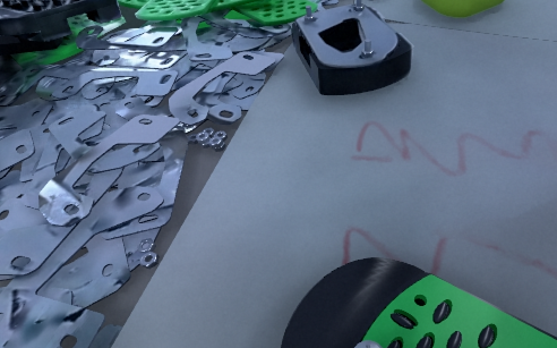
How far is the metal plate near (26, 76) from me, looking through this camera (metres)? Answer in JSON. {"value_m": 0.308}
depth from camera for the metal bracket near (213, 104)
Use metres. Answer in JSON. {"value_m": 0.243}
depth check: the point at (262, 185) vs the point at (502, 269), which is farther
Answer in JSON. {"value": "point at (262, 185)"}
